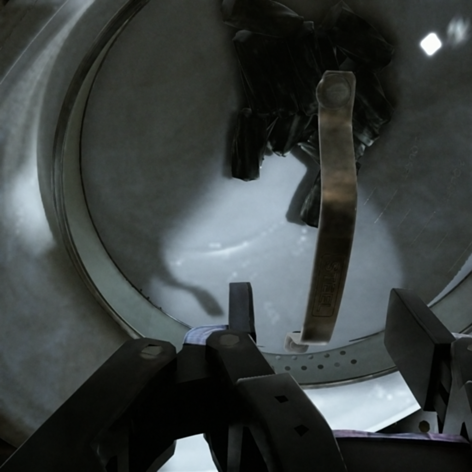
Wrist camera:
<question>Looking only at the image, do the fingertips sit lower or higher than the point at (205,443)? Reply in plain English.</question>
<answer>In the image, the fingertips appear higher than the point at (205,443).</answer>
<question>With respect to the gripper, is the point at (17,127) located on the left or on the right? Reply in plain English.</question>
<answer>Should be left.</answer>
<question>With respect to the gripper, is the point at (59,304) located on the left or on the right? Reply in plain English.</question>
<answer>Should be left.</answer>
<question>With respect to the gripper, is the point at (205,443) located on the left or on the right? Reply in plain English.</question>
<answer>Should be left.</answer>
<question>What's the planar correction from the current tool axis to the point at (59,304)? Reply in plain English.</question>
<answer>It's 10.8 cm left and 2.2 cm down in the gripper's frame.</answer>
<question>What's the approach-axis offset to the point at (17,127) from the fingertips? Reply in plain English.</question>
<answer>1.7 cm along the approach axis.</answer>
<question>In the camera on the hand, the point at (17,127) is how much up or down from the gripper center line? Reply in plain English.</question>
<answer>Nudge it 6.0 cm up.</answer>
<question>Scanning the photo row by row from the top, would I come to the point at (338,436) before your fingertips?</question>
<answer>No.</answer>
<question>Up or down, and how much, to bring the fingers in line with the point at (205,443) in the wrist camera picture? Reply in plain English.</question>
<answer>Target offset 10.2 cm down.</answer>
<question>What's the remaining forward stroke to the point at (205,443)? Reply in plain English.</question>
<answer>Something like 5.7 cm.</answer>
